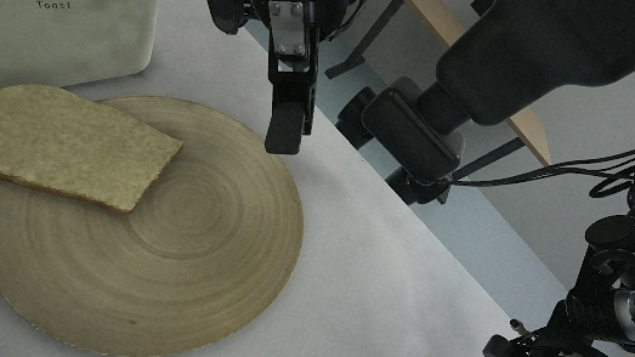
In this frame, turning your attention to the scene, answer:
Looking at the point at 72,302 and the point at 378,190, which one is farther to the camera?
the point at 378,190

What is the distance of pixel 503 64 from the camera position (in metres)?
0.492

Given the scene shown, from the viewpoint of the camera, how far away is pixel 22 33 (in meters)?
0.255

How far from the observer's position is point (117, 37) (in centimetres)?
31.8

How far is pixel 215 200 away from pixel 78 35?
0.215 meters

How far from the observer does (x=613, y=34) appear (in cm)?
39.2

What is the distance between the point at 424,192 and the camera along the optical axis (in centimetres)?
72.8

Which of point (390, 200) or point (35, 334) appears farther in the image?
point (390, 200)

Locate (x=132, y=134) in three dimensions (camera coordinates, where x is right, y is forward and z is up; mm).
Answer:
(-204, 311, 48)

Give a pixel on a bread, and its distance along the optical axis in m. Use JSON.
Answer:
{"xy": [124, 168], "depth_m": 0.291}

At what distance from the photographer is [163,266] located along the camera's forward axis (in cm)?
28.7

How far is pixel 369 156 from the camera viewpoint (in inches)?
73.93

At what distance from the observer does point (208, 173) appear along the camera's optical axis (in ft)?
1.203

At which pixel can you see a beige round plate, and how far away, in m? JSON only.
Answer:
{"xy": [186, 276], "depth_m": 0.292}

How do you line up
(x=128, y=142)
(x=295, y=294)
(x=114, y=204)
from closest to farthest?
1. (x=114, y=204)
2. (x=128, y=142)
3. (x=295, y=294)

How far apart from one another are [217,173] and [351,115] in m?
0.448

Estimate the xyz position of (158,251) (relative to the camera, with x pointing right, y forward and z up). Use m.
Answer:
(-0.169, 0.293, -0.079)

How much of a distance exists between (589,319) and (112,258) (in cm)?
51.4

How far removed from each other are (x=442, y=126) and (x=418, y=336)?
1.464 ft
